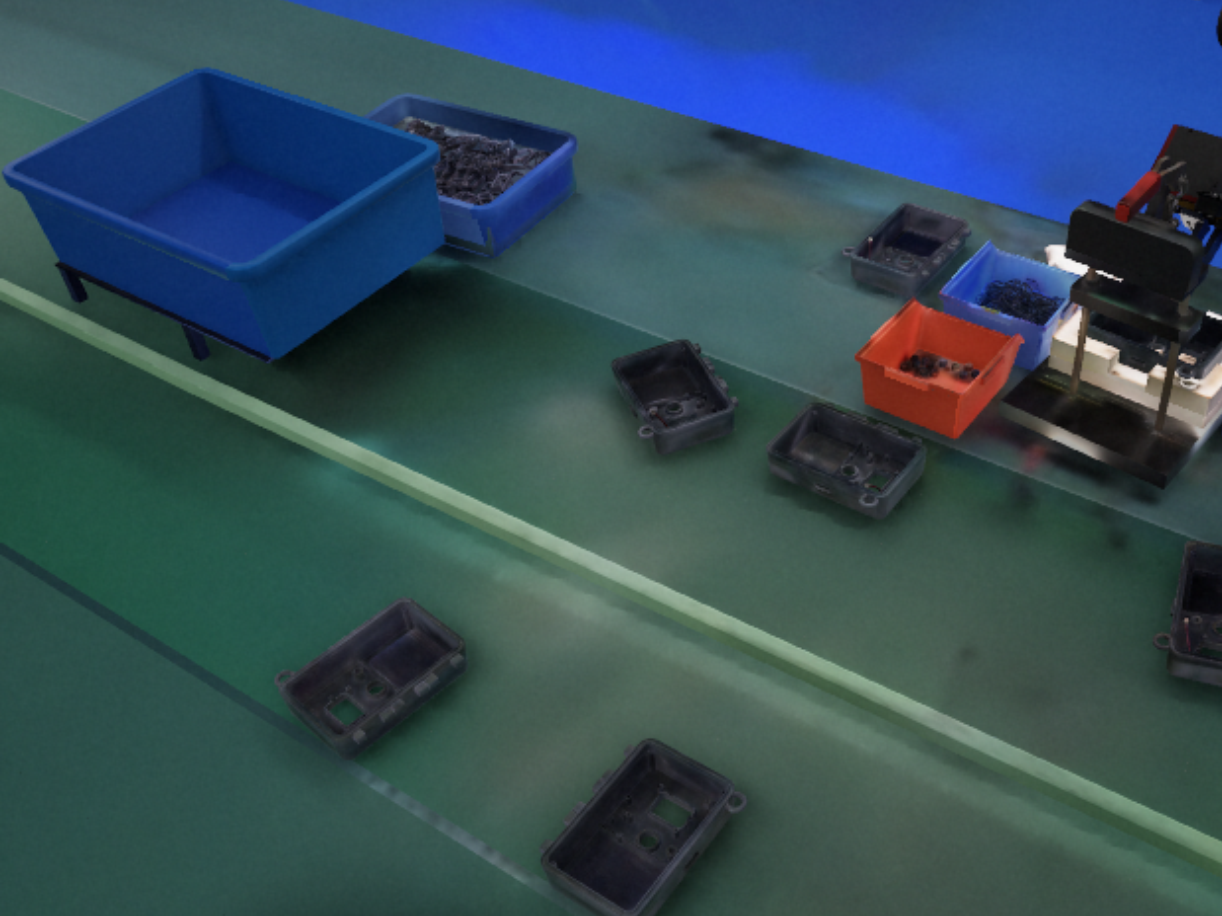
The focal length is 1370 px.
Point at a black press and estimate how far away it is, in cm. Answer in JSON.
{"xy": [1094, 393], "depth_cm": 141.8}
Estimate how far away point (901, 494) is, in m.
1.33
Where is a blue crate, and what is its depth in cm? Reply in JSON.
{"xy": [229, 162], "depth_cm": 178.9}
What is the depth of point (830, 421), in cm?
140.6
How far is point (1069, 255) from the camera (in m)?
1.28
